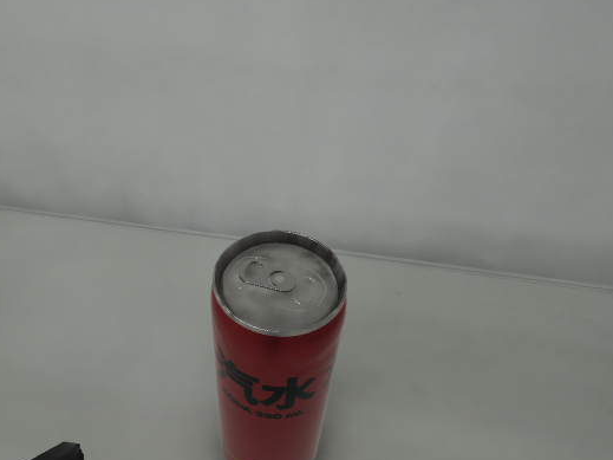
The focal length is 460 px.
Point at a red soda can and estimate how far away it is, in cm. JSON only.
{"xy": [298, 310], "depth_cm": 17.7}
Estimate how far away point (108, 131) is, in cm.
37.0
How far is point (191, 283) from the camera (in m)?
0.376
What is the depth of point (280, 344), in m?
0.169
